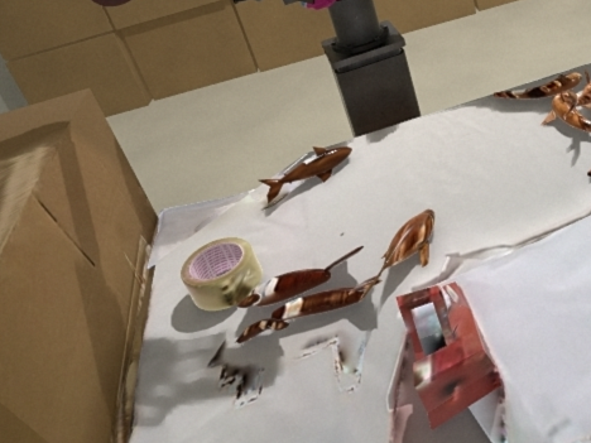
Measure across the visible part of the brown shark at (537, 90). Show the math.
Physical size ≈ 14.0 cm
Opposite edges: (508, 98), (582, 78)
Size in pixels = √((582 - 508)² + (98 - 78)²) = 77 px
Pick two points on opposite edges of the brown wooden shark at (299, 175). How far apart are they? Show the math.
Physical size ≈ 17.6 cm
Opposite edges: (266, 196), (347, 146)
Size in pixels = √((347 - 266)² + (196 - 146)²) = 95 px
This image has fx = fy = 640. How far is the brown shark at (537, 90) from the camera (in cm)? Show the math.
Depth = focal length × physical size / size in pixels = 640 × 14.0 / 77 = 116.4 cm
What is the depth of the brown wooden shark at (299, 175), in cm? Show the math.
Depth = focal length × physical size / size in pixels = 640 × 17.6 / 95 = 118.6 cm
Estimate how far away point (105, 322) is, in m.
0.844
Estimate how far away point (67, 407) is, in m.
0.688
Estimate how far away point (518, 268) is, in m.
0.806
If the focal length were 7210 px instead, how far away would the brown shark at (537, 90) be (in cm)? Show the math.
Depth = focal length × physical size / size in pixels = 7210 × 14.0 / 77 = 1310.9 cm
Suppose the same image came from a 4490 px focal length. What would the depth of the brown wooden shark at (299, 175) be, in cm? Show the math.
Depth = focal length × physical size / size in pixels = 4490 × 17.6 / 95 = 831.8 cm
